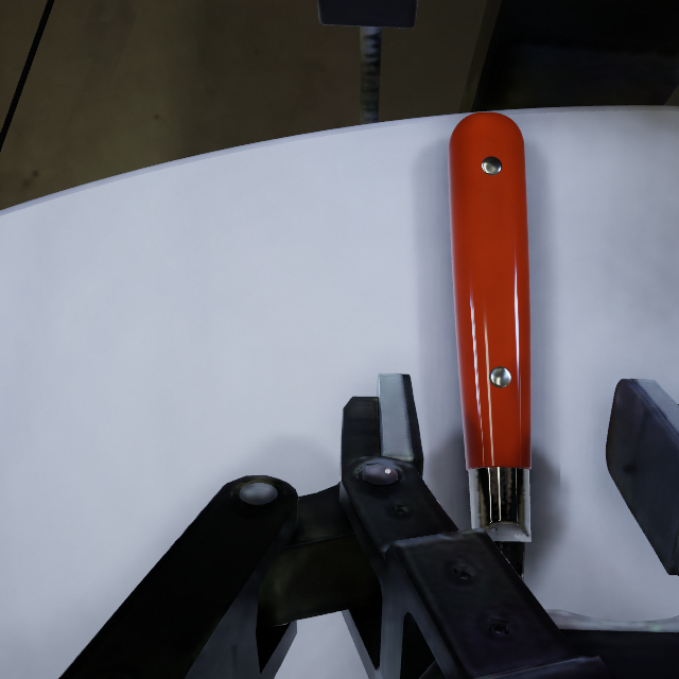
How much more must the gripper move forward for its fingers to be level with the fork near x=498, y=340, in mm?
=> 13
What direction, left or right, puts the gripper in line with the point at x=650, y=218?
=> right
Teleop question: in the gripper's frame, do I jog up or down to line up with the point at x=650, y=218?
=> up
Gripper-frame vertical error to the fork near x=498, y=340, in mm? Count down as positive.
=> -12
